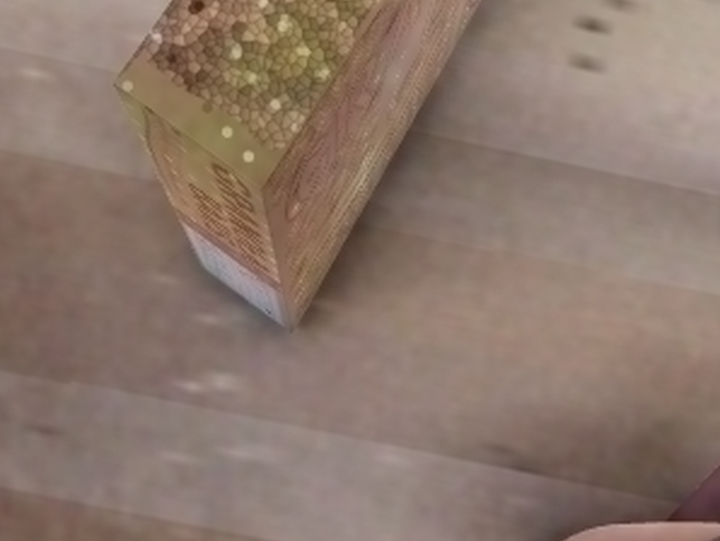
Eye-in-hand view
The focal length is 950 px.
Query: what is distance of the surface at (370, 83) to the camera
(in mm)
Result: The distance between the lens and the surface at (370, 83) is 218 millimetres.
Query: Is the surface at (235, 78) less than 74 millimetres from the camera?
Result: no
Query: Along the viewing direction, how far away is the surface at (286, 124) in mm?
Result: From where the picture was taken, the surface at (286, 124) is about 181 millimetres away.
